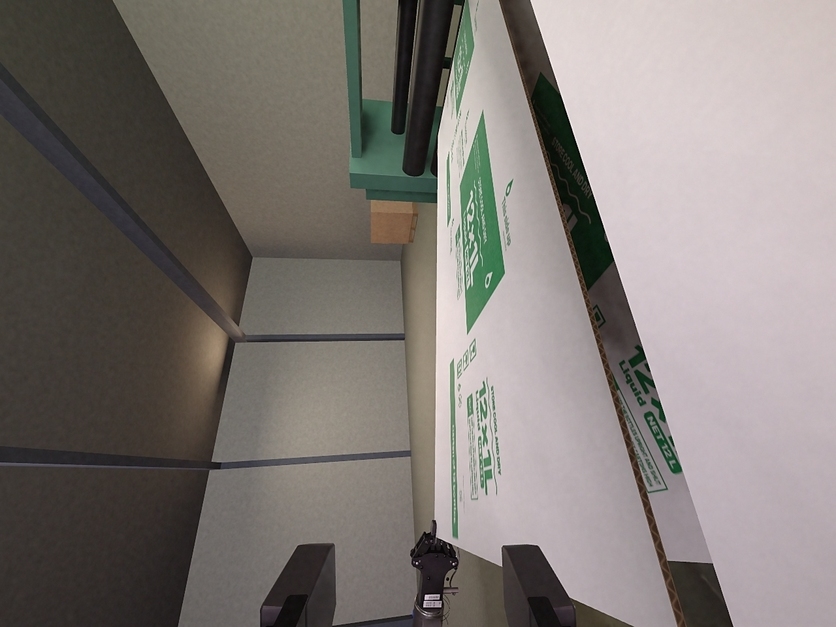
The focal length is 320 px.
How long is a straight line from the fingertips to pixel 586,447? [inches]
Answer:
7.0 inches
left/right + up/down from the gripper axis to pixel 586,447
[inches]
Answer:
4.4 inches to the right; 0.8 inches down
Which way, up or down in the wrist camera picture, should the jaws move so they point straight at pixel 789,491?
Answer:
Up
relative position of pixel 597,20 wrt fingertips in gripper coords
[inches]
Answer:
3.7 inches to the right; 8.7 inches up; 3.2 inches forward
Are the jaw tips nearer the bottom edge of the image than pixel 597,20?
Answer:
Yes
